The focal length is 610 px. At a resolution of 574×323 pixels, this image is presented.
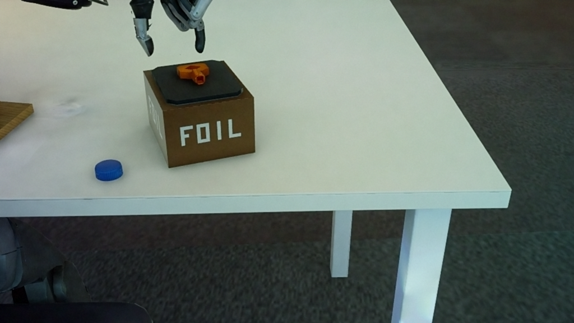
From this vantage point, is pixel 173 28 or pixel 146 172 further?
pixel 173 28

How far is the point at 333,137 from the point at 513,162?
1630 mm

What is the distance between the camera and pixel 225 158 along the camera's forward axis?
2.446 feet

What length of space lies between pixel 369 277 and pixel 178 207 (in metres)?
1.09

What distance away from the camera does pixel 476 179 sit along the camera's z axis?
2.322ft

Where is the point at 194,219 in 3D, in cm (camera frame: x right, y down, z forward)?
(-29.0, 18.2, 191.1)

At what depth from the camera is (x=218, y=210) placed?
68.6cm

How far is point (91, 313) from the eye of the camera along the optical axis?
2.759ft

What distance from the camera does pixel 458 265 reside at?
172.7 centimetres

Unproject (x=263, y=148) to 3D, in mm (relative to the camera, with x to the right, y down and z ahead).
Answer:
(-30, -17, 768)

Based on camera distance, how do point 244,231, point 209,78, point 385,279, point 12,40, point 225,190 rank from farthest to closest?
point 244,231 → point 385,279 → point 12,40 → point 209,78 → point 225,190

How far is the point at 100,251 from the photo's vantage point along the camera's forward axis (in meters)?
1.77

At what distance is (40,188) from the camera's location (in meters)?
0.68

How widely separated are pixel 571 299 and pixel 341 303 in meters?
0.61

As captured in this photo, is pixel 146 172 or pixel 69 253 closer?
pixel 146 172

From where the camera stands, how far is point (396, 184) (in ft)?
2.28

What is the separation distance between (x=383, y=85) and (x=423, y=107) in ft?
0.30
